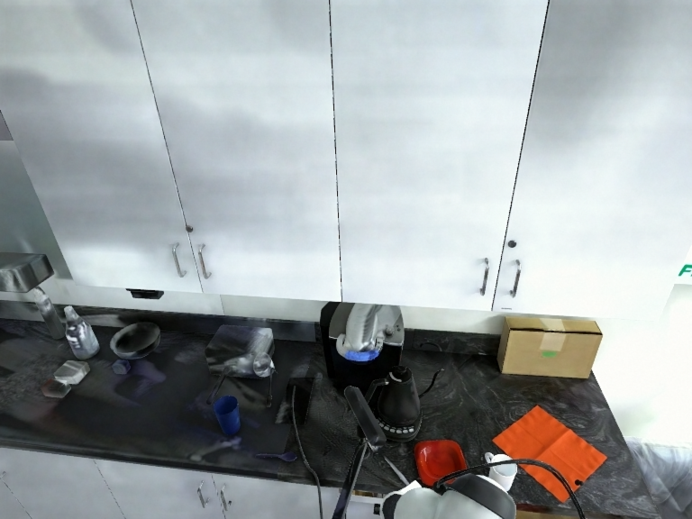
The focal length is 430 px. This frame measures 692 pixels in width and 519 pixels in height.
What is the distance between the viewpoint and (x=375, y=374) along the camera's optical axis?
153.2 centimetres

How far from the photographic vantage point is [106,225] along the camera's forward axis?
1.31m

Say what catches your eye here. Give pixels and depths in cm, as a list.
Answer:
- silver kitchen appliance (250, 351): 161.6 cm
- brown cardboard box (578, 356): 157.9 cm
- black gooseneck kettle (398, 407): 140.7 cm
- cabinet door (440, 200): 111.5 cm

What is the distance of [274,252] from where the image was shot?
1272 mm

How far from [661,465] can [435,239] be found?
1.27 meters

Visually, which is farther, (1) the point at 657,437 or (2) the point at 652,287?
(1) the point at 657,437

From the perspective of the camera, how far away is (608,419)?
1.47m

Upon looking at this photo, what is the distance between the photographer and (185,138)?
3.691 ft

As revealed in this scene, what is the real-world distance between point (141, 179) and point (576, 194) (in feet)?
3.79

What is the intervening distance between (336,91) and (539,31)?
447 mm

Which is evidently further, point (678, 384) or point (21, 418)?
point (678, 384)

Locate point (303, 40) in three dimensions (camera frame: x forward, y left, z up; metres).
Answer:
(0.964, 0.096, 0.492)

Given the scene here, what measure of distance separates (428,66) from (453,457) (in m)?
1.14

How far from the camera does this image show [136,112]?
110.7 centimetres

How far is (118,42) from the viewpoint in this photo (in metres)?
1.02

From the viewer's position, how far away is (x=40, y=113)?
114.6 centimetres

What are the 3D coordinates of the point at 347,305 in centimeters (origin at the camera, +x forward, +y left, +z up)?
(154.2, -0.5, -16.3)

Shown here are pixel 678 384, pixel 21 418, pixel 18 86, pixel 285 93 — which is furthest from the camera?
pixel 678 384
